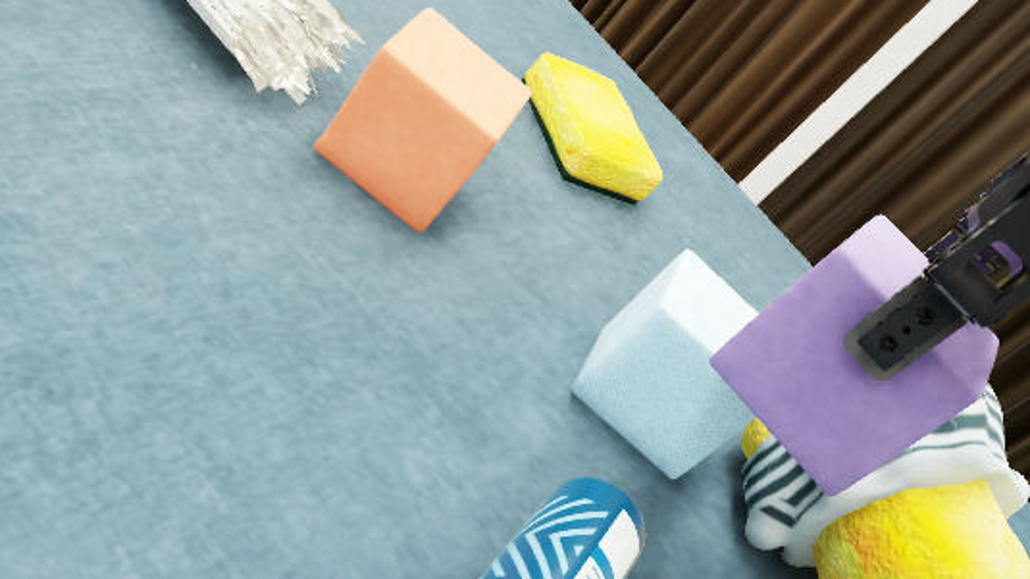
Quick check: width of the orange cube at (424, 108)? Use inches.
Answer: The true width of the orange cube at (424, 108) is 2.8 inches.
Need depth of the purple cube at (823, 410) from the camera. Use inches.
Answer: The z-distance from the camera to the purple cube at (823, 410) is 15.8 inches.
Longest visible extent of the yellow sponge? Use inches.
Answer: The true length of the yellow sponge, not its pixel size, is 4.4 inches.
